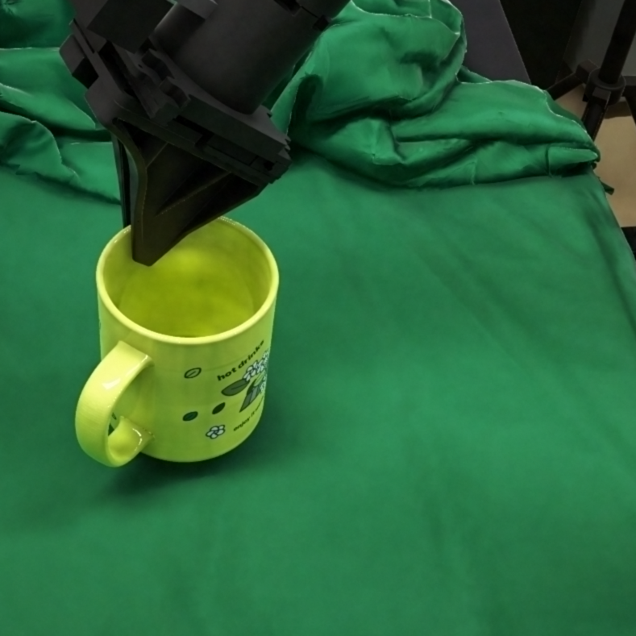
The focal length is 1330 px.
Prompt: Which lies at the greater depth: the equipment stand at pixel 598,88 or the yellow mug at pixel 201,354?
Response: Looks like the equipment stand.

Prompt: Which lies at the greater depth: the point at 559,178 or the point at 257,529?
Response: Looks like the point at 559,178.

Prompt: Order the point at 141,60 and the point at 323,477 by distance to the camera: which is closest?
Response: Looks like the point at 141,60.

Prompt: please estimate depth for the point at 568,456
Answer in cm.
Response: It's about 72.0 cm away.

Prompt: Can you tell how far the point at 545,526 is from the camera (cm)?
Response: Estimated at 68.9 cm.

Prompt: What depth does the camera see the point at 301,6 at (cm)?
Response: Maybe 55.9 cm.

